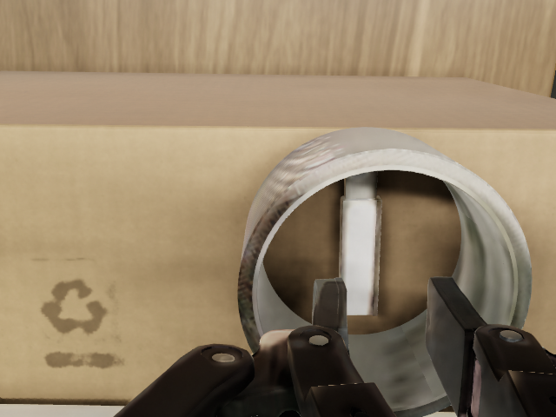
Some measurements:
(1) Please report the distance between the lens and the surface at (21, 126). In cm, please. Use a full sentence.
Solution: The camera is separated from the surface at (21, 126) by 21.5 cm.
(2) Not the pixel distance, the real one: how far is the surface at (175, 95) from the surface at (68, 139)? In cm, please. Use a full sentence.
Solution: The direct distance between the surface at (175, 95) and the surface at (68, 139) works out to 10.3 cm.
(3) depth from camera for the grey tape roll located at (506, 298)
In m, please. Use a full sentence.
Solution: Measured from the camera, the grey tape roll located at (506, 298) is 0.182 m away.
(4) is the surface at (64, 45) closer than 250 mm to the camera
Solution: Nope
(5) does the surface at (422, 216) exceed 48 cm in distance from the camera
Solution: Nope
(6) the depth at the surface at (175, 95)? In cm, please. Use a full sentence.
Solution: The distance from the camera to the surface at (175, 95) is 31.0 cm.
